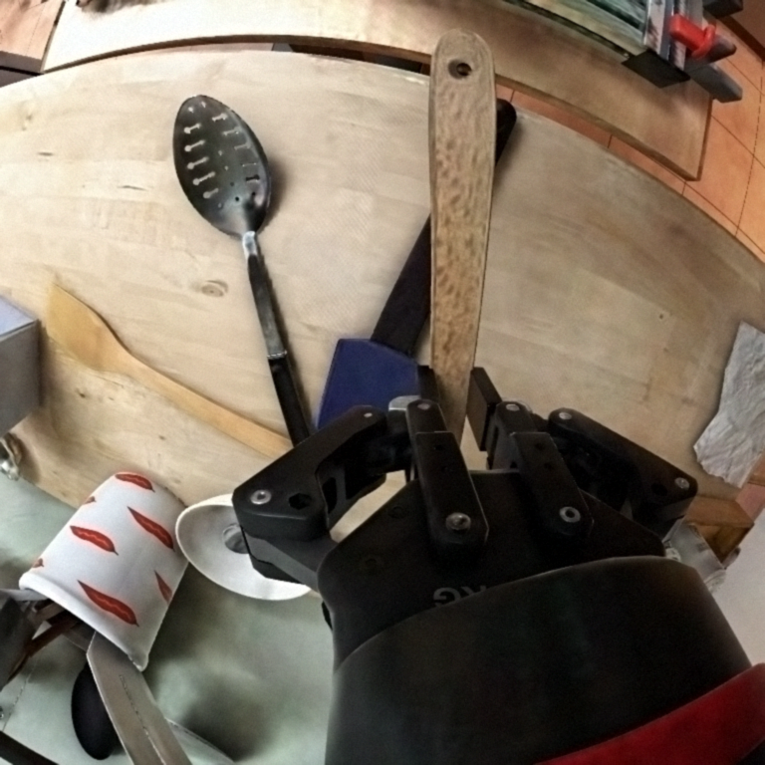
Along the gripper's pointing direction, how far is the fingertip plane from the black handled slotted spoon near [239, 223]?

Approx. 10.1 centimeters.

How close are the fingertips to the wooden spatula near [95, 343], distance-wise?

Around 31.0 centimeters, I'd say.

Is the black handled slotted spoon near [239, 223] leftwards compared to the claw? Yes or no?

Yes

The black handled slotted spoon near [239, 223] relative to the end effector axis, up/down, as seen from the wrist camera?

Should be 7.6 centimeters up.

